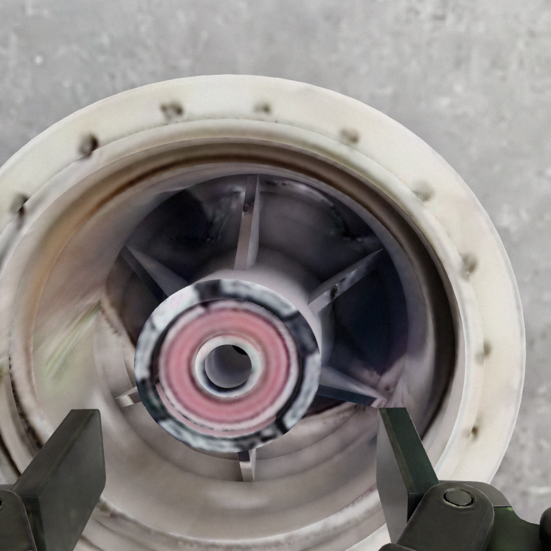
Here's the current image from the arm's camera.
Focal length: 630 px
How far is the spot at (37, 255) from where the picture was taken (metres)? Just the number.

0.175

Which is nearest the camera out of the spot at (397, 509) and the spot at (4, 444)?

spot at (397, 509)

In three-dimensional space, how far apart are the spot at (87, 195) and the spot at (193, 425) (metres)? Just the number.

0.069

